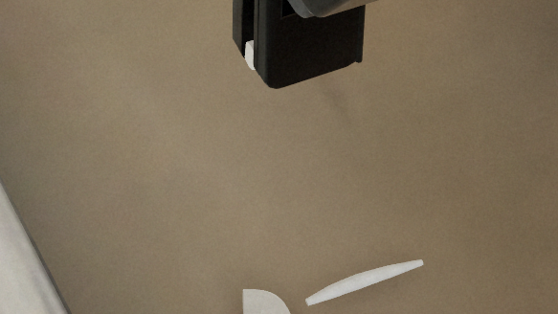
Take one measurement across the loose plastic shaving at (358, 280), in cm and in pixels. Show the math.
Real size ≈ 2.9 cm
Endpoints: (305, 299), (421, 259)
Apparent size = sqrt((421 - 305)^2 + (299 - 259)^2) = 123 px
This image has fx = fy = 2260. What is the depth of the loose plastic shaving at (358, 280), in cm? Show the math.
Distance = focal length * real size / apparent size = 2260 * 2.9 / 123 = 53.3 cm
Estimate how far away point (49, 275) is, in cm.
44.2
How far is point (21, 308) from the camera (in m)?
0.440
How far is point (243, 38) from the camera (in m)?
0.453
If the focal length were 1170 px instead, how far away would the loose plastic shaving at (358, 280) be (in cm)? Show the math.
Distance = focal length * real size / apparent size = 1170 * 2.9 / 123 = 27.6 cm
